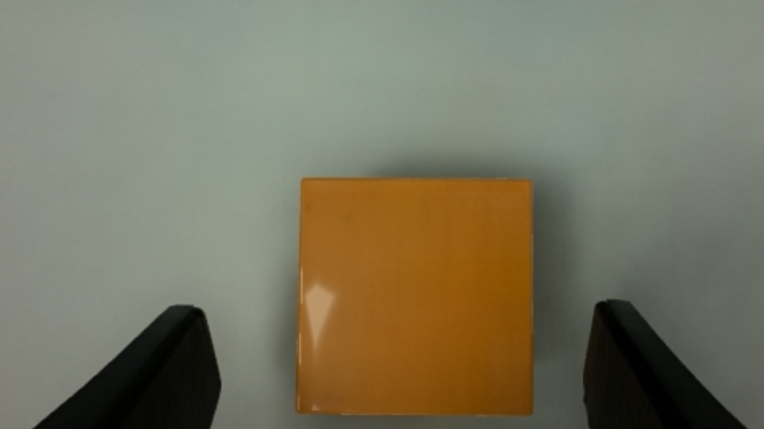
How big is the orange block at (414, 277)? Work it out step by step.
Physical span: about 3.9 cm
Opposite edges: (414, 177), (414, 414)
Span in pixels = 414 - 177 = 237 px
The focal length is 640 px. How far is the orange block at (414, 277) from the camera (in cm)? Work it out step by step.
Depth = focal length * physical span / span in pixels = 640 * 3.9 / 237 = 10.5 cm
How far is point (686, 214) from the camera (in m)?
0.147
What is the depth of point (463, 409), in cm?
10.6
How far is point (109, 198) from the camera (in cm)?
14.9
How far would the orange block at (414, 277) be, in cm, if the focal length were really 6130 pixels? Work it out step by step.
Depth = focal length * physical span / span in pixels = 6130 * 3.9 / 237 = 100.9 cm
